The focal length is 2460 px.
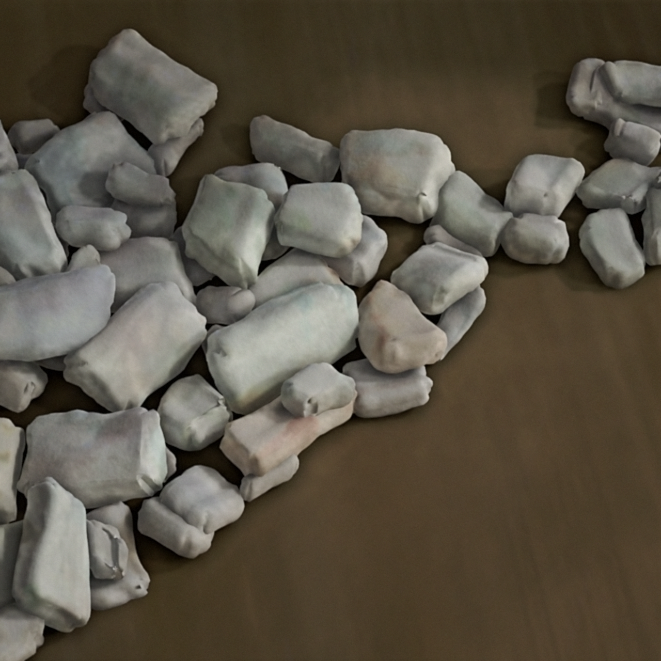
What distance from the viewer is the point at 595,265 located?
59.1cm

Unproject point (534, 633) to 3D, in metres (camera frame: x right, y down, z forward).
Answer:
(0.045, 0.067, 0.544)

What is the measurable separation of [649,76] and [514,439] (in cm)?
10.7

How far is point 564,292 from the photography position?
593 mm

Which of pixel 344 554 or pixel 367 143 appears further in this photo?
pixel 367 143

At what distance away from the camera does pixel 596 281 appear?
0.595 meters

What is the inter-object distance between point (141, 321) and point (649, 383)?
0.395 ft

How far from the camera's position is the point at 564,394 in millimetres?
577

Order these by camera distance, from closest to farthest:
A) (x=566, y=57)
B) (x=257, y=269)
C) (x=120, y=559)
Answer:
(x=120, y=559) → (x=257, y=269) → (x=566, y=57)

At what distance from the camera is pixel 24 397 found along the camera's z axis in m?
0.559

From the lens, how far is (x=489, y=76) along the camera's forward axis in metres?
0.628

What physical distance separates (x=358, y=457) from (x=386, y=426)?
1.1 centimetres

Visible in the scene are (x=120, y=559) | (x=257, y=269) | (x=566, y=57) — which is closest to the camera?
(x=120, y=559)

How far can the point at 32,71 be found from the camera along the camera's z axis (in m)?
0.624

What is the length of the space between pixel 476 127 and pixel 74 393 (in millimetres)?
125

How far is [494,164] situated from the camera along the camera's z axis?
24.12 inches

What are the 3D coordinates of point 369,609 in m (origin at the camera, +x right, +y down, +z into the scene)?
(0.009, 0.062, 0.546)

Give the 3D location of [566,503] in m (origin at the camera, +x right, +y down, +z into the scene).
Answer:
(0.054, 0.040, 0.561)

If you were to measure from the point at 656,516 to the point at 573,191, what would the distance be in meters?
0.088

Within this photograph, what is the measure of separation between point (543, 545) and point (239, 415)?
77 millimetres

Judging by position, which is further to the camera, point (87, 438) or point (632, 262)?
point (632, 262)

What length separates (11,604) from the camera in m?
0.535

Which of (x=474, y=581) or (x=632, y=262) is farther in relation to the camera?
(x=632, y=262)
